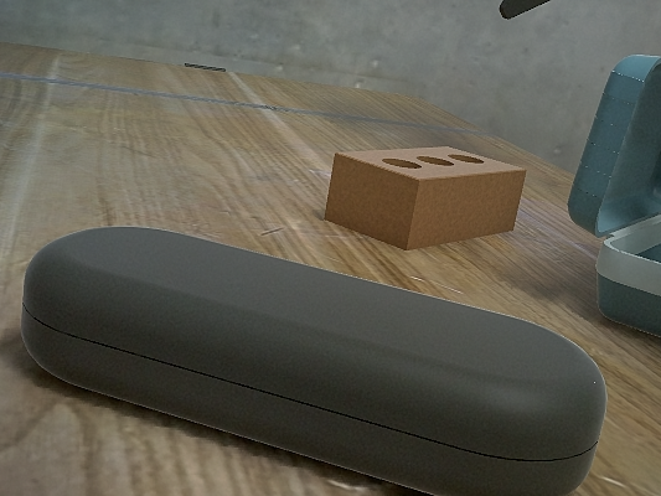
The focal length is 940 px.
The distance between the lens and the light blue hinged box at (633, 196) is 0.449 m.
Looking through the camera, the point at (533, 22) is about 1.110 m away.
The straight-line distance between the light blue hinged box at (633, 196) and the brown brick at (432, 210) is 0.098 m.
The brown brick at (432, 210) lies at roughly 0.441 m from the camera.
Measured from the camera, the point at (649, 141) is 0.440 m away.
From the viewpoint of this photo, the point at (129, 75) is 0.859 m away.
